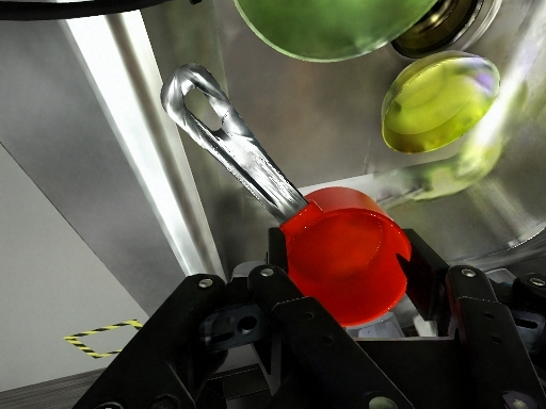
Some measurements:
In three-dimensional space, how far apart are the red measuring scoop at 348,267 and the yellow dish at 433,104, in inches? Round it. 12
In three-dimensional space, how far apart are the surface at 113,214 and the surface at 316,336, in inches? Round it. 8
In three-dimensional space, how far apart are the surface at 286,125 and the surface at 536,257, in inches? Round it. 15
